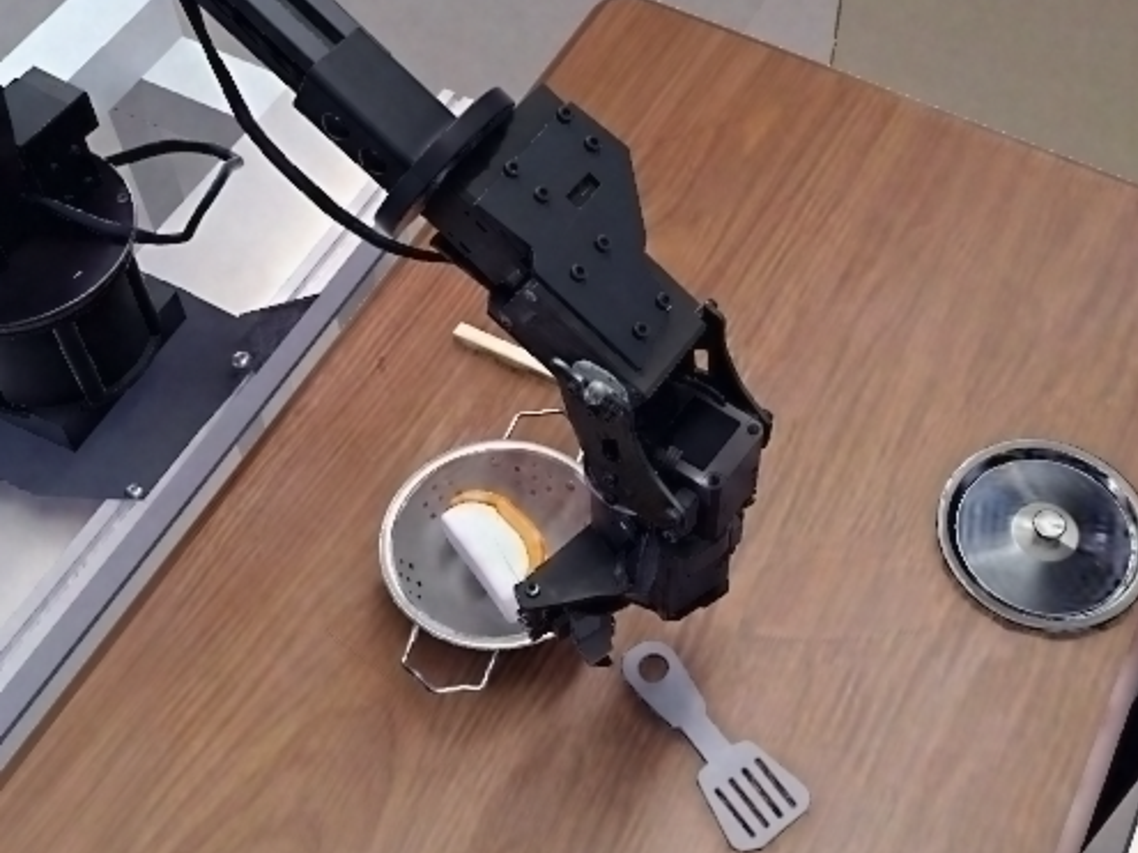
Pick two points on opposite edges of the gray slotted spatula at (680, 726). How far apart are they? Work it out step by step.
True size ~ 9.6 cm
Edges: (620, 664), (783, 832)
Size in pixels = sqrt((783 - 620)**2 + (832 - 664)**2) = 234 px
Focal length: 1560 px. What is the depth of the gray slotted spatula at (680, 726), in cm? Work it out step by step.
Distance from the camera = focal length * true size / size in pixels = 1560 * 9.6 / 234 = 64.0 cm
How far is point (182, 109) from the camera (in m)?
0.905
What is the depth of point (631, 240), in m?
0.441
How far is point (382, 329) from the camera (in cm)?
73.6
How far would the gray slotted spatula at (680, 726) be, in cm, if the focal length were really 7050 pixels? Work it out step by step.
Distance from the camera = focal length * true size / size in pixels = 7050 * 9.6 / 234 = 289.2 cm
